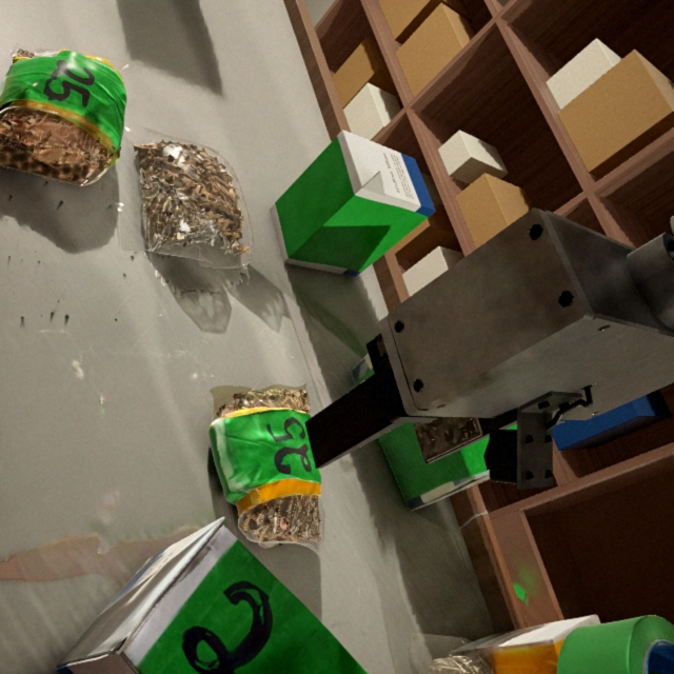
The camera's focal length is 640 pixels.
Could you check which is nearer to the camera, the spot at pixel (296,265) or the spot at pixel (359,389)?
a: the spot at pixel (359,389)
b: the spot at pixel (296,265)

a

How far is the spot at pixel (50,368) from where the picture was taken?
a: 27.1 cm
b: 39.6 cm

b

20 cm — is the green white carton near (357,184) closer than that to the camera?
a: Yes
b: No

b

From this vantage point, how far off is the spot at pixel (100,219)?
a: 32.2 cm
b: 21.8 cm
c: 14.7 cm
d: 47.6 cm

d

